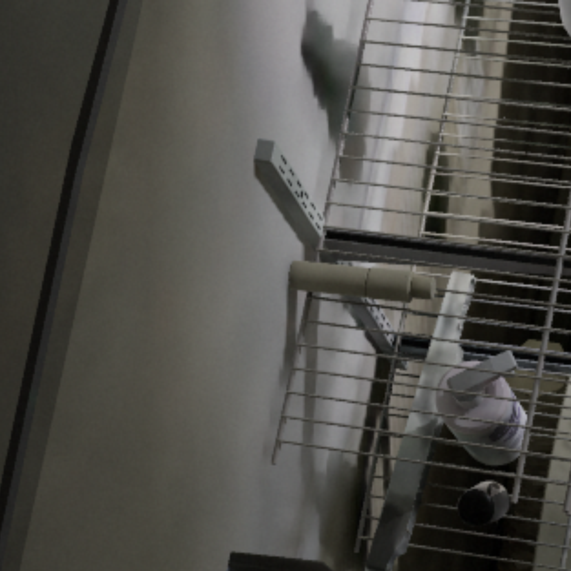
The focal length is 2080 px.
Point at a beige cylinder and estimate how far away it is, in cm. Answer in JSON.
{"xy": [349, 283], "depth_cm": 208.1}
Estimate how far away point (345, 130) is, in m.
2.149
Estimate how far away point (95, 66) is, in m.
1.115
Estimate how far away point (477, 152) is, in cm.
292.6
